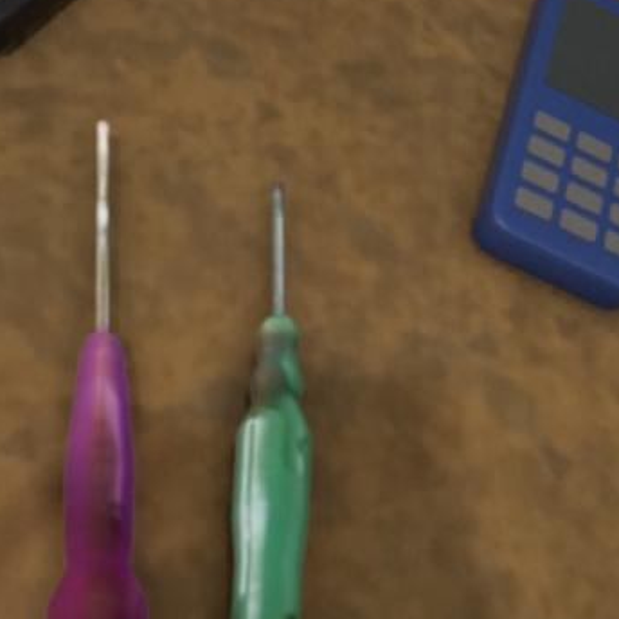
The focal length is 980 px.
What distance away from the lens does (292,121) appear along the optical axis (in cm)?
27.0

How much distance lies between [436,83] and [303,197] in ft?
0.215

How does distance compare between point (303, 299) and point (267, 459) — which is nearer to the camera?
point (267, 459)

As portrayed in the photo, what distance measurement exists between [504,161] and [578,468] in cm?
8.5

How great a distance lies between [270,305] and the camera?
238 mm

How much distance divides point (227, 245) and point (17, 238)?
0.051 meters

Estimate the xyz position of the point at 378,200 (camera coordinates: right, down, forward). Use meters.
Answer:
(0.018, -0.029, 0.266)

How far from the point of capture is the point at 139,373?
218mm

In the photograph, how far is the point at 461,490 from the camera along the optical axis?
231 mm

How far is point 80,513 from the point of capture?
182 millimetres

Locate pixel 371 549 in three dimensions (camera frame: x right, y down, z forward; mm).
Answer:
(14, 54, 216)

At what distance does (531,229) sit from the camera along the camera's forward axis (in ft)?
0.856

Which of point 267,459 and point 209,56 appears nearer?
point 267,459

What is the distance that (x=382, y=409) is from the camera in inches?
9.24

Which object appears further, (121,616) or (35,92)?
(35,92)

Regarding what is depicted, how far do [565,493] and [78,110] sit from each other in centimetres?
15.4

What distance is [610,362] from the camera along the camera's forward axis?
266mm
